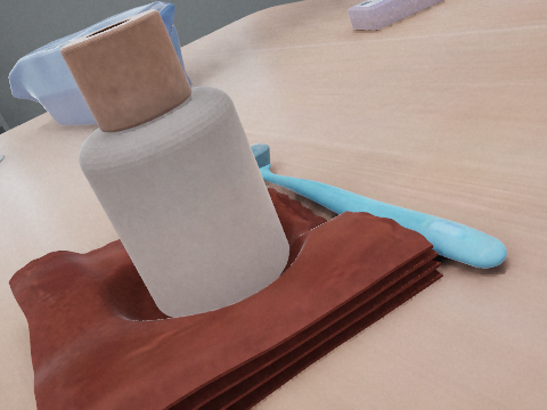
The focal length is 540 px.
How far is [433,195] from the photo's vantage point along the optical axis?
240 mm

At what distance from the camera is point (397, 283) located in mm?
187

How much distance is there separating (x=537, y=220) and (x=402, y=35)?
0.335 meters

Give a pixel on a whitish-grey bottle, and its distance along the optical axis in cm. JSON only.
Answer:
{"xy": [171, 203], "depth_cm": 18.3}

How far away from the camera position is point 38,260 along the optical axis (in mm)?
258

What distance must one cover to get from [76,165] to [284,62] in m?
0.238

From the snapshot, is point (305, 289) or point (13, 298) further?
point (13, 298)

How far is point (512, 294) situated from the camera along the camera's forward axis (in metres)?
0.173

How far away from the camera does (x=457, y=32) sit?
444 millimetres

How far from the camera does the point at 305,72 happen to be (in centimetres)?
50.1

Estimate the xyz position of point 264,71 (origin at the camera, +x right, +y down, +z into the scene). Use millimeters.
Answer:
(-9, -141, 563)

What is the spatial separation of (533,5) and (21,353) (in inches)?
17.38

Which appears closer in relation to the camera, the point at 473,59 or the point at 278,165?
the point at 278,165

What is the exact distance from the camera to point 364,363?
0.552ft

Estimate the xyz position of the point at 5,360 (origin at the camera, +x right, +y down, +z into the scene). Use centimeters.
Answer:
(-12.3, 7.1, 24.1)

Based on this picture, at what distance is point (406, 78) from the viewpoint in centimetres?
38.9

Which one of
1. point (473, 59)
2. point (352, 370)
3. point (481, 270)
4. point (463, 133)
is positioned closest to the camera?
point (352, 370)

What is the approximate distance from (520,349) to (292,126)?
25.4 centimetres
